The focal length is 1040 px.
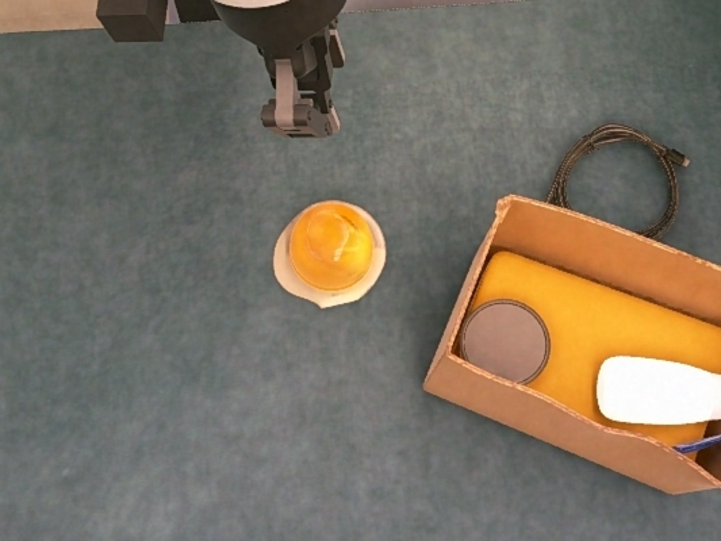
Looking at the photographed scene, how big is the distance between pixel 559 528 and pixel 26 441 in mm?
446

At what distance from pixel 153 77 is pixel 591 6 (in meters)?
0.41

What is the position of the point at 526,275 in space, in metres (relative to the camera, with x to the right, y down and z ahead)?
(0.134, 0.004, 0.838)

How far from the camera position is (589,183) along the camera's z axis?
3.066 feet

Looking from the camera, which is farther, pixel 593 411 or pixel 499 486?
pixel 499 486

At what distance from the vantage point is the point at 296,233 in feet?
2.85

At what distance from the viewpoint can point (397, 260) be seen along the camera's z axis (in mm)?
912

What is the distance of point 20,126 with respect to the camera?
3.067ft

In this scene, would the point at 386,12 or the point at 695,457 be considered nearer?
the point at 695,457

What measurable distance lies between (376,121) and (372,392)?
0.813 feet

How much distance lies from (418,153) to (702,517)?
396 mm

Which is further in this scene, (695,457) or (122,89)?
(122,89)

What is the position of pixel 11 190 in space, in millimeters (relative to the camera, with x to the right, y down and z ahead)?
(-307, -71, 919)

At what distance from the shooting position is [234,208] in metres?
0.92

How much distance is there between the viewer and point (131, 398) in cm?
87.5

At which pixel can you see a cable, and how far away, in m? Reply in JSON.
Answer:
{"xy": [660, 153], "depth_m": 0.933}

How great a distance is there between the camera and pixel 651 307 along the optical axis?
0.83 metres

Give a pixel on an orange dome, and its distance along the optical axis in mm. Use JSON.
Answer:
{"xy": [328, 257], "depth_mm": 855}

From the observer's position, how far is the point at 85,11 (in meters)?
1.79
